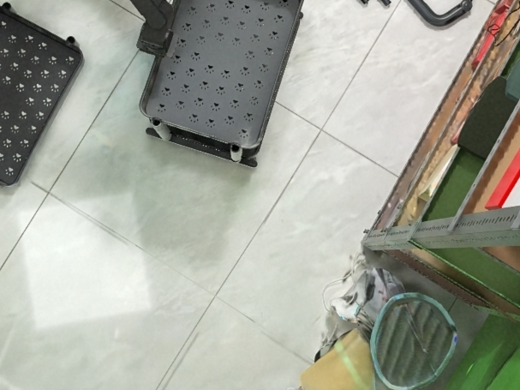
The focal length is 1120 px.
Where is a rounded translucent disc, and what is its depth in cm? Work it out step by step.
Position in the image: (402, 333)
Opposite edges: (389, 387), (433, 299)
Size in pixels = √((433 - 389)² + (387 - 299)²) = 98 px
True size ≈ 27.6 cm
Distance = focal length × true size / size in pixels = 1120 × 27.6 / 98 = 315.4 cm
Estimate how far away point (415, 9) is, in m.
3.42
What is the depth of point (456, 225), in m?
1.96
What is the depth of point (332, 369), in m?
3.19
